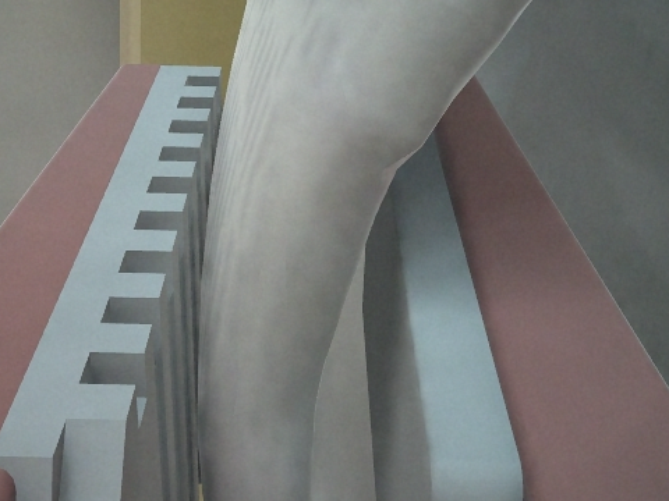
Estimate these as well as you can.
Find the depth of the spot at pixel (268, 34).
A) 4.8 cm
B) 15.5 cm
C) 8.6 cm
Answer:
A) 4.8 cm
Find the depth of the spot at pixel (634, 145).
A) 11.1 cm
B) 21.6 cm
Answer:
A) 11.1 cm
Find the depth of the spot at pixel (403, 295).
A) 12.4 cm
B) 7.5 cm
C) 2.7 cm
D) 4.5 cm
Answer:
D) 4.5 cm
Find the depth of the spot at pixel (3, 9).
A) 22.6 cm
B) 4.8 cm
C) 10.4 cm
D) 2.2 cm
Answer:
A) 22.6 cm
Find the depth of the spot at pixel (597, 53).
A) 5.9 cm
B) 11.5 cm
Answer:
B) 11.5 cm
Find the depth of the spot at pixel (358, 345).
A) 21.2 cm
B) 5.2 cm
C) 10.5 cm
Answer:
C) 10.5 cm
